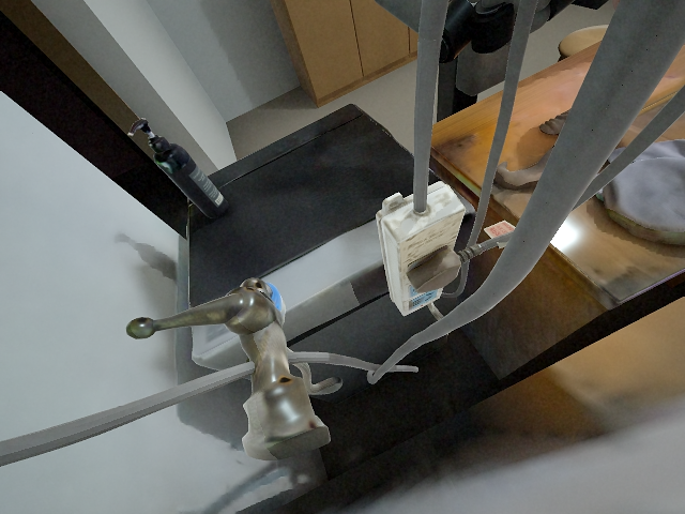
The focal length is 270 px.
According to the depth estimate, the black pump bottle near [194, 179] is 0.569 metres from the camera.
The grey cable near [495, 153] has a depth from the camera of 0.171 metres.
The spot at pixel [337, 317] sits 0.542 metres from the camera.
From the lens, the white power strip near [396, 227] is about 0.171 metres away.
